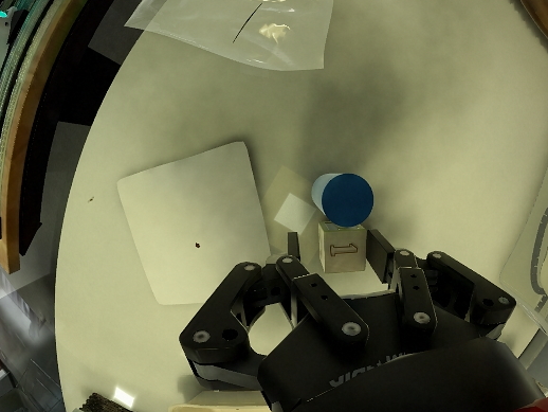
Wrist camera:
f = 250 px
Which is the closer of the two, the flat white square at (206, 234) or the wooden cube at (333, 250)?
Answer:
the wooden cube
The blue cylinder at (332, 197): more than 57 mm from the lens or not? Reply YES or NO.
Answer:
YES
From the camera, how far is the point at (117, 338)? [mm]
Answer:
218 mm
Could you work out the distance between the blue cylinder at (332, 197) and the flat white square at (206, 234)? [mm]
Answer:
111 mm
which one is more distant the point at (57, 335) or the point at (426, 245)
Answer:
the point at (57, 335)
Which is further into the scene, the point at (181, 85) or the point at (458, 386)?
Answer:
the point at (181, 85)
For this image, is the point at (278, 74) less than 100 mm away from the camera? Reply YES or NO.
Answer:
NO
